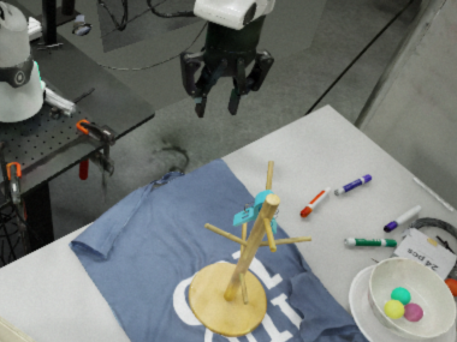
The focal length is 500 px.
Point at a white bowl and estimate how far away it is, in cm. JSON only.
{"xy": [404, 270], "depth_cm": 109.3}
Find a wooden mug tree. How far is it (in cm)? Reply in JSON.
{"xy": [220, 304], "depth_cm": 102.5}
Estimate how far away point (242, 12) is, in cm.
59.6
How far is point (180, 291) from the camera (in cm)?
104.4
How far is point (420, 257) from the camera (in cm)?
114.1
